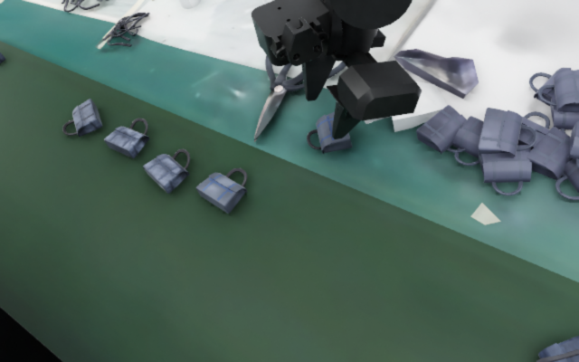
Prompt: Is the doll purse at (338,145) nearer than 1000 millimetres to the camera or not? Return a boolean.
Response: true

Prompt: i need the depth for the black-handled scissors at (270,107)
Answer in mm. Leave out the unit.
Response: 649

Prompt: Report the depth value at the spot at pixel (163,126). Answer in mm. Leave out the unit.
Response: 690

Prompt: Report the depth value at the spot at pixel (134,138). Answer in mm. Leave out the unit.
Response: 664

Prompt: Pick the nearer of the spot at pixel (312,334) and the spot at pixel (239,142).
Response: spot at pixel (312,334)

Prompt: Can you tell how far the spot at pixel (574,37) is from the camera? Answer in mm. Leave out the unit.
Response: 612

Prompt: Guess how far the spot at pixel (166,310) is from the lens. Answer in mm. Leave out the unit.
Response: 534

